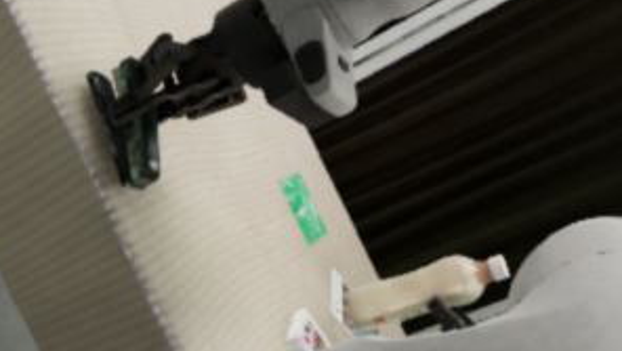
**Which one is farther, camera-wise: the picture card at pixel (x=341, y=288) or the black stapler at pixel (x=135, y=167)? Answer in JSON.**
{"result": "picture card"}

**Which one is farther, camera-wise: the point at (x=232, y=192) or the green packet at pixel (x=293, y=192)? Answer in JSON.**
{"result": "green packet at pixel (x=293, y=192)"}

**Which one is farther, camera-wise: the beige bottle at pixel (x=389, y=307) or the point at (x=74, y=59)? Answer in JSON.**
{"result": "beige bottle at pixel (x=389, y=307)"}

**Which one is farther, camera-wise: the point at (x=202, y=125) or the point at (x=576, y=129)? Answer in JSON.**
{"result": "point at (x=576, y=129)"}

**Which one is farther, camera-wise: the point at (x=494, y=261) or the point at (x=444, y=143)? Answer in JSON.**
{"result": "point at (x=444, y=143)"}

**Guess how far the point at (x=40, y=114) is from the lens. Report lengths in centimeters. Answer in JSON.**
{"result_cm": 63.2}

